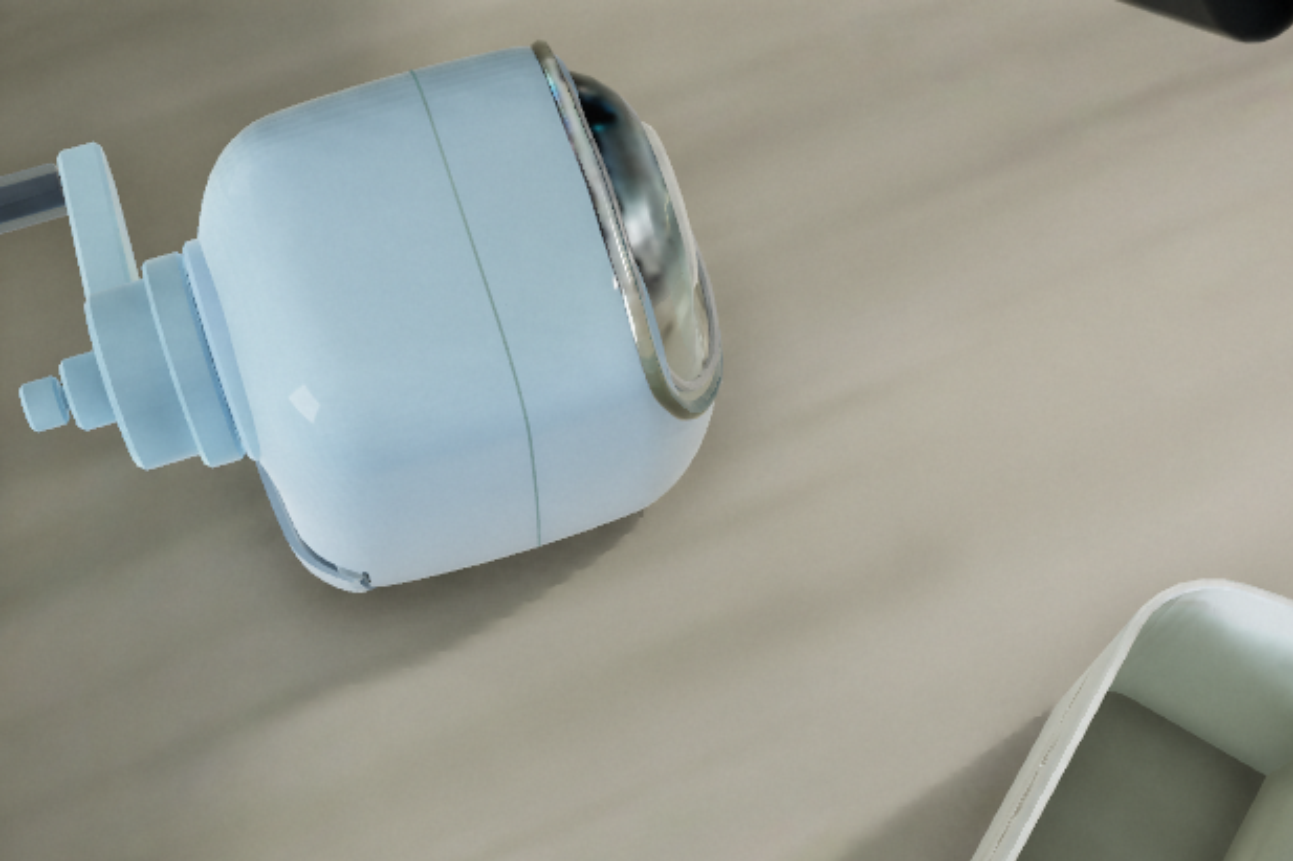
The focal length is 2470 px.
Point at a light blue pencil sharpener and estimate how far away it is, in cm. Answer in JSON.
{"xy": [371, 292], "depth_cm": 34.3}
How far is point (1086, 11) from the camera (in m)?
0.46
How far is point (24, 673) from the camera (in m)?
0.41
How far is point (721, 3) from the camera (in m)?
0.46
